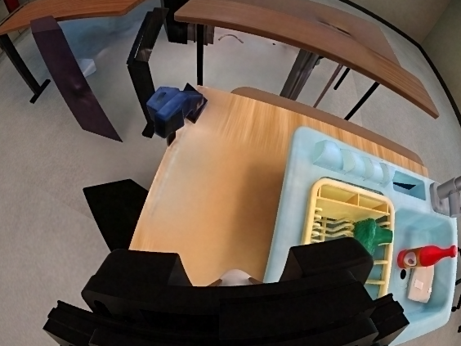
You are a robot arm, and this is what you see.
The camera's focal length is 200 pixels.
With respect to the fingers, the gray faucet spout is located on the right.
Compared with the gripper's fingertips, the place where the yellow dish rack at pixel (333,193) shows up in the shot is higher.
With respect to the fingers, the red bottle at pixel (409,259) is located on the right.
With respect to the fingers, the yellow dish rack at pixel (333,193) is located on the right.
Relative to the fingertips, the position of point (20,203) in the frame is higher.
